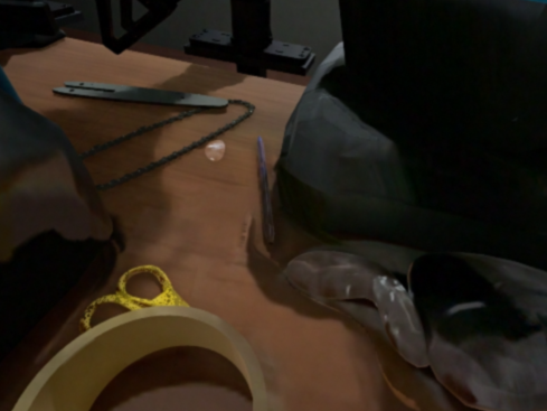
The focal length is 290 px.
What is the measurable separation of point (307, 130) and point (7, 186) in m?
0.158

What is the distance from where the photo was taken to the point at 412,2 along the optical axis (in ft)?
0.655

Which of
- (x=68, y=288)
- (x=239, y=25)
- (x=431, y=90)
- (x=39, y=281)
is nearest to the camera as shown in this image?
(x=39, y=281)

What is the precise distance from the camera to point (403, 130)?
20.3 centimetres

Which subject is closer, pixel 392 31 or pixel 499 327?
pixel 499 327

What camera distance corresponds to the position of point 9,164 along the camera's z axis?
131 millimetres

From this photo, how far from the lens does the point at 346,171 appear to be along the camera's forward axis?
7.69 inches

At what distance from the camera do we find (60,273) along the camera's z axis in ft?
0.519

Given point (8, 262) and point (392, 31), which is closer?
point (8, 262)

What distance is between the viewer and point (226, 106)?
0.374 meters

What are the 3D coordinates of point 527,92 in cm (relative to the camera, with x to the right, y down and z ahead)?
(13.9, -6.0, 15.9)

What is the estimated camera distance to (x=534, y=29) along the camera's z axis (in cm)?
14.1

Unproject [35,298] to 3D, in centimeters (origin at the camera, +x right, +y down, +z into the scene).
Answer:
(-11.5, 4.7, 14.7)

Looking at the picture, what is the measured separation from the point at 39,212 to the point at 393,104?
23.5 centimetres

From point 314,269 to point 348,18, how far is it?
21.5 centimetres

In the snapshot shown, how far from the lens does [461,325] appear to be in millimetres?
131

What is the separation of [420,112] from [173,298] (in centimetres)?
21.8

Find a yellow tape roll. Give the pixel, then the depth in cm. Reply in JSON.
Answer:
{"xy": [62, 401], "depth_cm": 11.5}

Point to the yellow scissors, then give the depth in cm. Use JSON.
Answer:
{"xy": [170, 295], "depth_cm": 17.7}

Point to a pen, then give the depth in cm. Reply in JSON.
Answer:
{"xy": [261, 152], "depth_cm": 29.6}

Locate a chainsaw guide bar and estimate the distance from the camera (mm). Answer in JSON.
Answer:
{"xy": [95, 94], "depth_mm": 378}

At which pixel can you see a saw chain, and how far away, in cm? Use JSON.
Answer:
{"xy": [162, 160], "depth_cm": 28.5}
